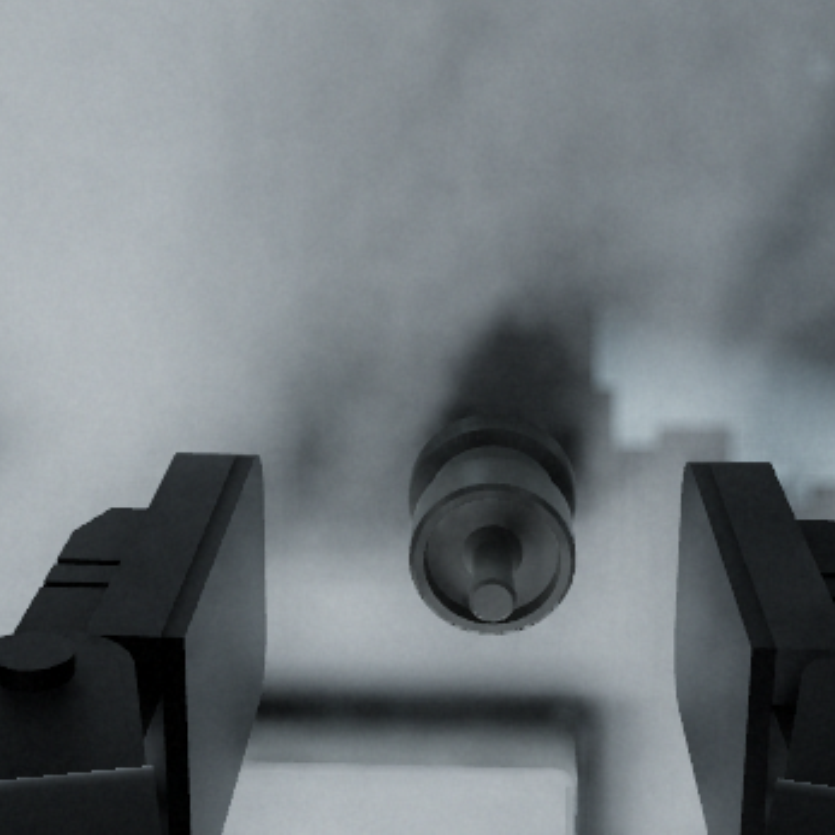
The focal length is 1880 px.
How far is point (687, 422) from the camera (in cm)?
16.5
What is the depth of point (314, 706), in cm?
17.5
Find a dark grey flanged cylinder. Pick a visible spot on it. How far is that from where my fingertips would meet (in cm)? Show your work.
Where the fingertips would meet: pixel (470, 593), depth ≈ 15.4 cm
Dark grey flanged cylinder: pixel (487, 506), depth ≈ 15.3 cm
Ahead = object depth − fingertip depth = 15.3 − 15.4 = -0.1 cm
Right of the fingertips ≈ 0.1 cm
Down from the fingertips ≈ -0.7 cm
Total distance = √(ahead² + right² + down²) = √((-0.1)² + 0.1² + (-0.7)²) = 0.7 cm
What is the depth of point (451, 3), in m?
0.154
